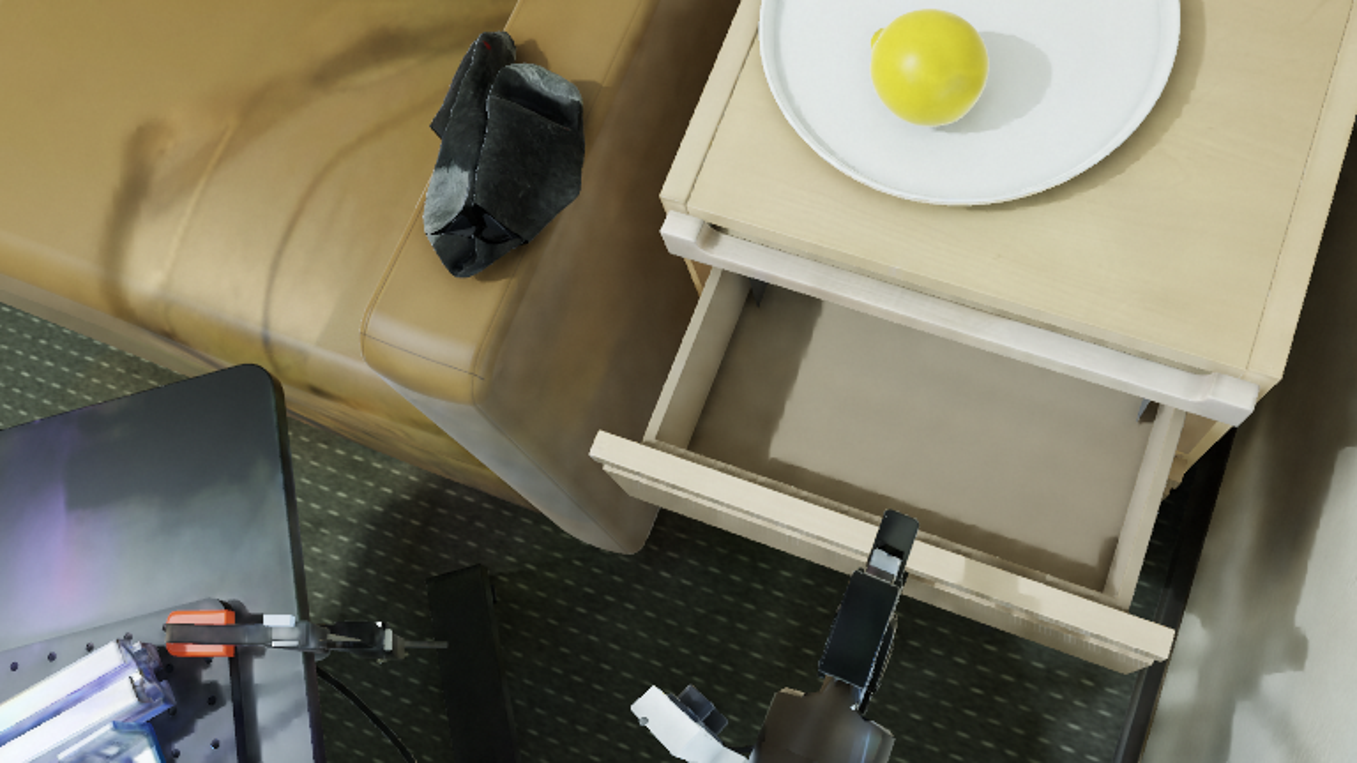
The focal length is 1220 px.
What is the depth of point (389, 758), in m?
1.457
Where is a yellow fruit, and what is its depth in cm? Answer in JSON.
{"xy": [928, 85], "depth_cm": 73.1}
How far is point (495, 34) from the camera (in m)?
0.873
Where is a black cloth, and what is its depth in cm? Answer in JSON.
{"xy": [499, 145], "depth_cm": 81.3}
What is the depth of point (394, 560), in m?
1.530
